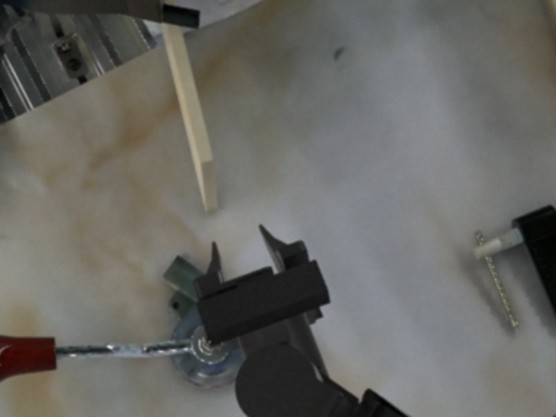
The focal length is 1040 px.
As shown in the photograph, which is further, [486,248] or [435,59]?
[435,59]

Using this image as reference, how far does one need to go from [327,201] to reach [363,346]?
14.5cm

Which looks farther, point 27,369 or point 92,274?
point 92,274

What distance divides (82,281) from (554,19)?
54.1 centimetres

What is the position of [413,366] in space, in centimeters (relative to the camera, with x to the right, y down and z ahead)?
(12.7, 14.8, 97.9)

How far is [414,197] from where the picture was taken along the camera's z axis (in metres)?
1.02

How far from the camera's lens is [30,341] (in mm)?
895

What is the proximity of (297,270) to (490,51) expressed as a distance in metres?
0.44

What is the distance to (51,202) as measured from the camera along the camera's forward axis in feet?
3.30

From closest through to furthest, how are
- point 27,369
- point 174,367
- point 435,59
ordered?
point 27,369 < point 174,367 < point 435,59

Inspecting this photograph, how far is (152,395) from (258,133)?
27.4 cm

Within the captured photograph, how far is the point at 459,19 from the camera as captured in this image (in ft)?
3.51

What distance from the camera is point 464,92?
104.9cm

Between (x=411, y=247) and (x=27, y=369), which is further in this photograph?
(x=411, y=247)

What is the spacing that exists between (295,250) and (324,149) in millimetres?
256

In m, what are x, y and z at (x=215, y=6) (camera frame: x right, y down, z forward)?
(-0.064, -0.207, 1.063)

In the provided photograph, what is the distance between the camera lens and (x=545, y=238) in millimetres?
993

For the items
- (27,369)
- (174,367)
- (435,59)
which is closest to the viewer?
(27,369)

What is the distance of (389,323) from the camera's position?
988 mm

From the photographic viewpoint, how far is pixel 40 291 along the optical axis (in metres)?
0.98

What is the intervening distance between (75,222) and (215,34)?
0.785ft

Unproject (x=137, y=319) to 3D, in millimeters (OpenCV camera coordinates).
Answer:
(-133, 105, 981)

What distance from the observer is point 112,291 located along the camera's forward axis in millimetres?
987
